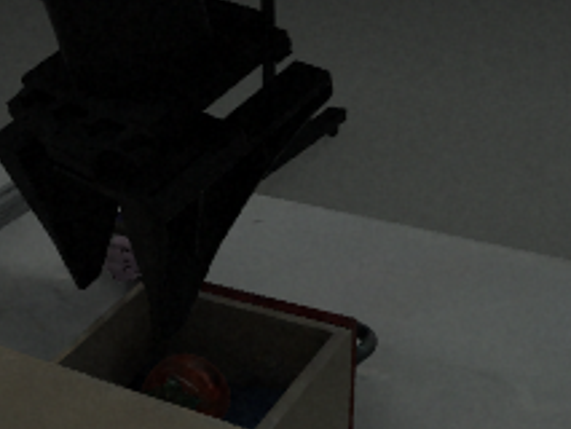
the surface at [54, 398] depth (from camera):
39.9cm
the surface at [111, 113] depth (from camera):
37.1cm
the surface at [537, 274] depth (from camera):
69.6cm
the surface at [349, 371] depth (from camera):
48.3cm
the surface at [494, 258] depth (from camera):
71.6cm
